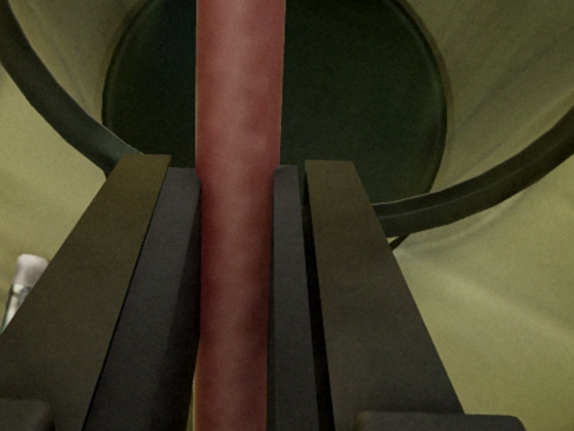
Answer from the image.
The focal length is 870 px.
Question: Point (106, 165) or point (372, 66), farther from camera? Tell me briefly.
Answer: Point (372, 66).

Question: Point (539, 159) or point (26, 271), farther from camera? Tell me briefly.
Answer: Point (26, 271).

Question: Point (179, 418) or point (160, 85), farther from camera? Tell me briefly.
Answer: Point (160, 85).

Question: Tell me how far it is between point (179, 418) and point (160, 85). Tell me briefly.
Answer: Around 0.153m.

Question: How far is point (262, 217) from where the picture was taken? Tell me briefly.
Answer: I'd estimate 0.072m.

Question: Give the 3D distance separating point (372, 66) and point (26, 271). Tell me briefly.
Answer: Just about 0.092m.

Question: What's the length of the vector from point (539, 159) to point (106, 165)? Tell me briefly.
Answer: I'd say 0.051m.

